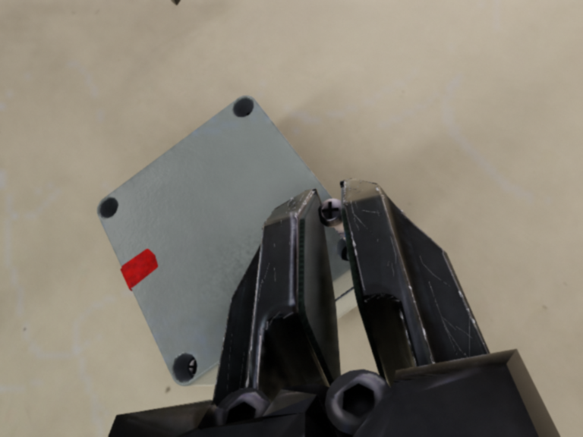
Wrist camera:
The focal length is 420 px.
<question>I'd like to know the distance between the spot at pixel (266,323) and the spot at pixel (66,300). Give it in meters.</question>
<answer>0.199 meters.</answer>
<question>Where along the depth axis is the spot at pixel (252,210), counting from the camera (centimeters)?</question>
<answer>14.1 centimeters.</answer>
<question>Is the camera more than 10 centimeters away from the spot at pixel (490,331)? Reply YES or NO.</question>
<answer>YES.</answer>
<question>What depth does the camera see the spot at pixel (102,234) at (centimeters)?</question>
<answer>22.9 centimeters.</answer>
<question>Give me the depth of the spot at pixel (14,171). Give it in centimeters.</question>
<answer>26.2 centimeters.</answer>
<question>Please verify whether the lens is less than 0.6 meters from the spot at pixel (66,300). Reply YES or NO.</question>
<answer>YES.</answer>
